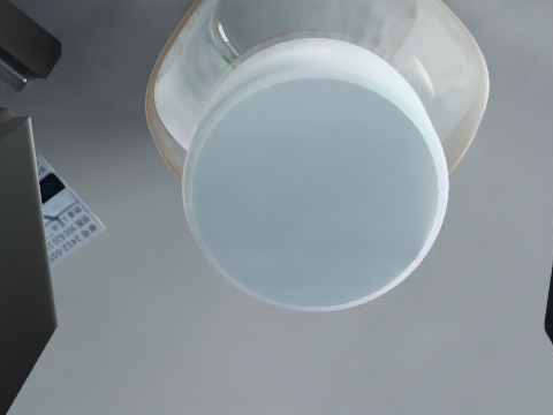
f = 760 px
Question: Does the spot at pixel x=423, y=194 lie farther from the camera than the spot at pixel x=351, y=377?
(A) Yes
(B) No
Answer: B

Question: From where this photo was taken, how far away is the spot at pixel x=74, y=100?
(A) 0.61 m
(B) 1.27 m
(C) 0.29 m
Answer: C

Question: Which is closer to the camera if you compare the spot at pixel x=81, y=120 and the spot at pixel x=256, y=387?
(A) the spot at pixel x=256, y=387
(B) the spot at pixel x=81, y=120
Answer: B

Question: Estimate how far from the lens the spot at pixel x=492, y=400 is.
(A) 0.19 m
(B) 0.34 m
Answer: B

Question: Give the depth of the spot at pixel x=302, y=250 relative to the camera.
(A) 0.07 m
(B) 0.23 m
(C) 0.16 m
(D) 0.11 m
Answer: D

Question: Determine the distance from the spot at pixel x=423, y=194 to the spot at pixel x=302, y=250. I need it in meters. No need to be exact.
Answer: 0.02 m

